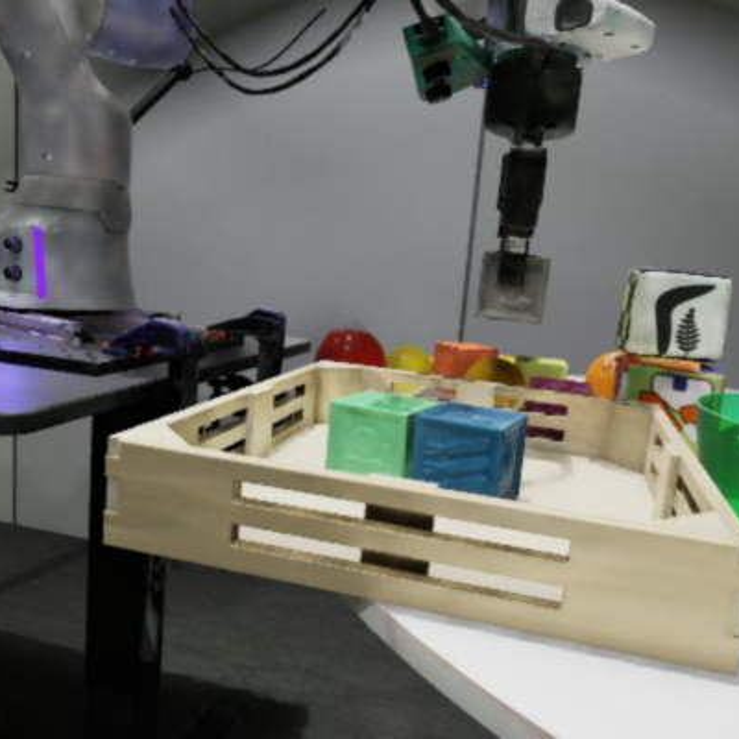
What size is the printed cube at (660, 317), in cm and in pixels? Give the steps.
Physical size ≈ 8.7 cm
Endpoints: (621, 312), (725, 327)
Apparent size = sqrt((725 - 621)^2 + (327 - 312)^2) = 105 px
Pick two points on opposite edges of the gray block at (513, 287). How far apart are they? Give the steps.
Physical size ≈ 5.3 cm
Endpoints: (480, 283), (546, 291)
Apparent size = sqrt((546 - 480)^2 + (291 - 283)^2) = 66 px
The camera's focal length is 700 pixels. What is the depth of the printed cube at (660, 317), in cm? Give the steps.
Depth = focal length * physical size / apparent size = 700 * 8.7 / 105 = 58.0 cm
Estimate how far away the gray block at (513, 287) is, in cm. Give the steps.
Depth = focal length * physical size / apparent size = 700 * 5.3 / 66 = 56.2 cm
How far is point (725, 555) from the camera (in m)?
0.27
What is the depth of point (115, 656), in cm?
82.4
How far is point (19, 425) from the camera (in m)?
0.48
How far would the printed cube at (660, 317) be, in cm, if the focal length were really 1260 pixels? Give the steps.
Depth = focal length * physical size / apparent size = 1260 * 8.7 / 105 = 104.4 cm
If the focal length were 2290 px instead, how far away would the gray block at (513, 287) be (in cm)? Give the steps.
Depth = focal length * physical size / apparent size = 2290 * 5.3 / 66 = 183.9 cm
